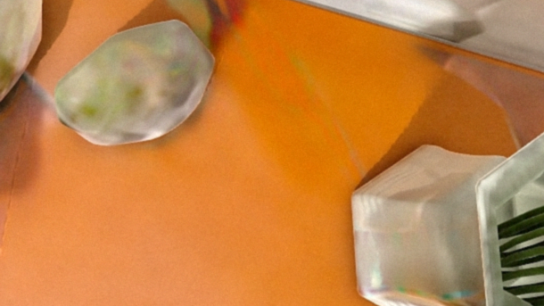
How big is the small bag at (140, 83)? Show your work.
Real size ≈ 7.9 cm
Edges: (80, 134), (197, 36)
Apparent size = sqrt((197 - 80)^2 + (134 - 36)^2) = 153 px
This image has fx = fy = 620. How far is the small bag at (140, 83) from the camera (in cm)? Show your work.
Distance from the camera = focal length * real size / apparent size = 620 * 7.9 / 153 = 32.0 cm
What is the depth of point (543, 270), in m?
0.231
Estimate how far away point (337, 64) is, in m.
0.400
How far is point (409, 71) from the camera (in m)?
0.411
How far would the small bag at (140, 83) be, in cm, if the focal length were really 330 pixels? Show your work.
Distance from the camera = focal length * real size / apparent size = 330 * 7.9 / 153 = 17.0 cm
